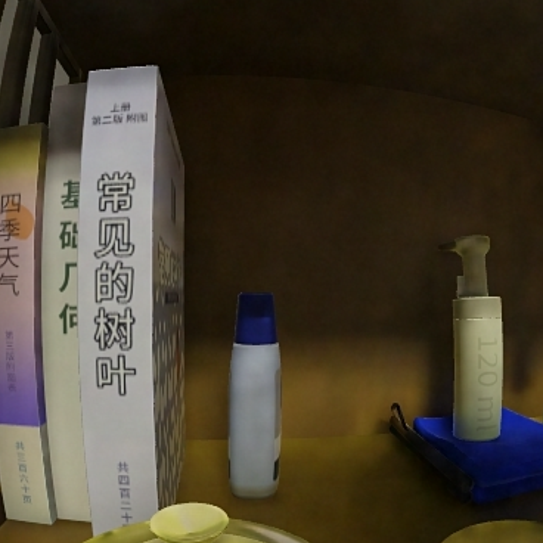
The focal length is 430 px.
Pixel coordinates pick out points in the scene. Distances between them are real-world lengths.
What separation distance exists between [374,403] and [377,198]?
199 millimetres

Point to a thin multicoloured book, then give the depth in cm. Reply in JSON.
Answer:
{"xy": [22, 217], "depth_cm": 20.4}

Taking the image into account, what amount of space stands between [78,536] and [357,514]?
0.554 feet

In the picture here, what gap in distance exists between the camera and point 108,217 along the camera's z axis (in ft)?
0.59

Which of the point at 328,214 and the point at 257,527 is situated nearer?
the point at 257,527

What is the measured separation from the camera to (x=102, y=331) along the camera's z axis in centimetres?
17.6

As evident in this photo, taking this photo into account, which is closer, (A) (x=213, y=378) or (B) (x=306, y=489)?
(B) (x=306, y=489)

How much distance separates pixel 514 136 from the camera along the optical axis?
441 mm

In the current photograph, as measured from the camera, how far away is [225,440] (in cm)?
37.7

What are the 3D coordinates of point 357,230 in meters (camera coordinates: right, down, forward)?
(0.083, -0.040, 0.406)

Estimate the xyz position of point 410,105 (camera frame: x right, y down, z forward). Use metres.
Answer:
(0.151, -0.179, 0.424)

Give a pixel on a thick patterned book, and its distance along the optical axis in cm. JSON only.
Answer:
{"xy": [137, 465], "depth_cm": 17.4}

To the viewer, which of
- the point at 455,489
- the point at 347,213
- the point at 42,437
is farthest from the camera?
the point at 347,213

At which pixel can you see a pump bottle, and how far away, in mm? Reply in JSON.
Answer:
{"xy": [486, 371], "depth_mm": 332}

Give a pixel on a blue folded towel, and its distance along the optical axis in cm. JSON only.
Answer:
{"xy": [534, 468], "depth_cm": 23.8}

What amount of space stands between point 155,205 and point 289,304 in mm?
223

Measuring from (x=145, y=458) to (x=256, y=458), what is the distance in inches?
3.87

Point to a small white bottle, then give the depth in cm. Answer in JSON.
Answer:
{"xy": [251, 481], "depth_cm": 25.2}

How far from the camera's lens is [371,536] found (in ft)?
0.67

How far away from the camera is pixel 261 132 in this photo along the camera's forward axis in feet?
1.31

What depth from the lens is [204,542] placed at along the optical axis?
0.284 feet

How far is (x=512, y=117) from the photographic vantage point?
443 millimetres
